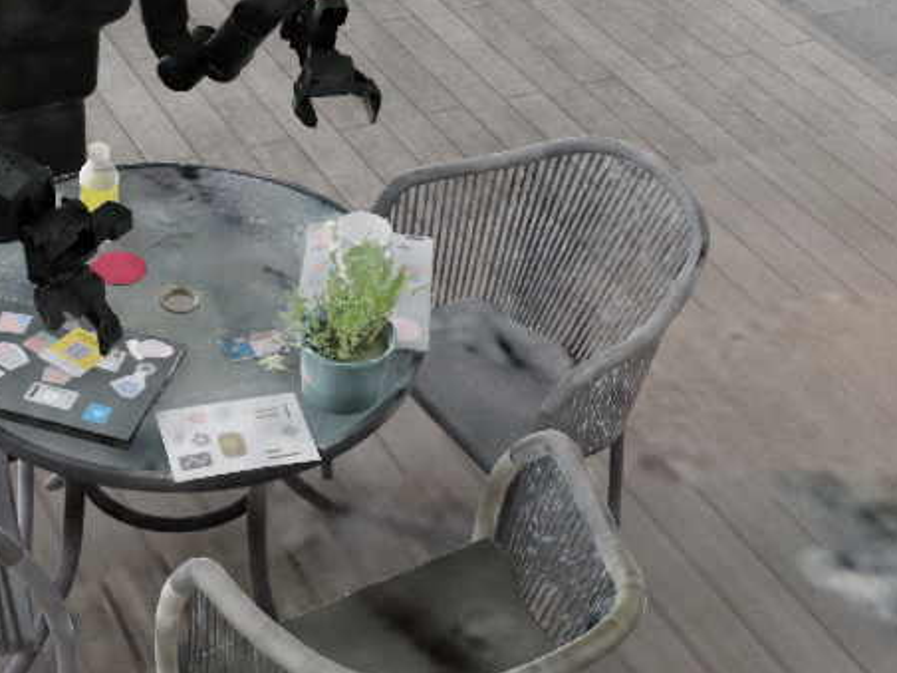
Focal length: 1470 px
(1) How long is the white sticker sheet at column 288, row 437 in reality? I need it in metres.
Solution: About 0.2 m
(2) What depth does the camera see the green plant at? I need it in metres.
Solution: About 2.1 m
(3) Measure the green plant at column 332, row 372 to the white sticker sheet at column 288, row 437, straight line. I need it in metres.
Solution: About 0.1 m
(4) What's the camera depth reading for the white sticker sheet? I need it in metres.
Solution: About 2.1 m
